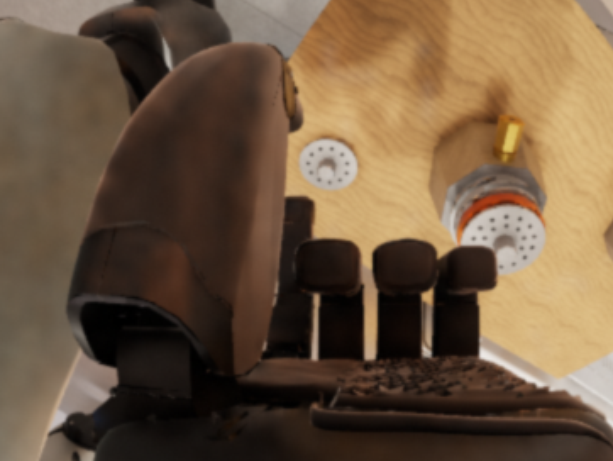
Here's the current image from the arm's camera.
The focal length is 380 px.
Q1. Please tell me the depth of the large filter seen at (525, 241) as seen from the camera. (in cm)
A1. 18.2 cm.

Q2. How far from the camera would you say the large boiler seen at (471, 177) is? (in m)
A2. 0.196 m.

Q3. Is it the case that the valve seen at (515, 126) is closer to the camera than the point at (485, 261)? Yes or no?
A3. No.

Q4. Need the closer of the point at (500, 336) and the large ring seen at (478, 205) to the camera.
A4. The large ring seen at (478, 205).

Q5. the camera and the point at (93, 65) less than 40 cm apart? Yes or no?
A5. Yes.

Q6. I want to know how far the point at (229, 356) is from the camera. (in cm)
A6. 4.6 cm.

